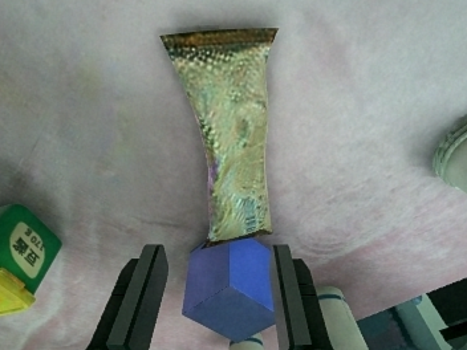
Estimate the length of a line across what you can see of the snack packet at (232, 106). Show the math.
Physical span: about 17.1 cm
Opposite edges: (218, 30), (258, 235)
Apparent span = sqrt((258 - 218)^2 + (235 - 30)^2) = 209 px
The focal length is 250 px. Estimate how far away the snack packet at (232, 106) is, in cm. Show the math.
Distance from the camera = focal length * physical span / apparent span = 250 * 17.1 / 209 = 20.5 cm
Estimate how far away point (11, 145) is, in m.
0.222
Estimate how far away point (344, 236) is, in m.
0.282
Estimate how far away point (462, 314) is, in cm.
38.5
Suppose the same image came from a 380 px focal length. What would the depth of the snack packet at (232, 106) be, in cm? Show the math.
Distance from the camera = focal length * physical span / apparent span = 380 * 17.1 / 209 = 31.1 cm
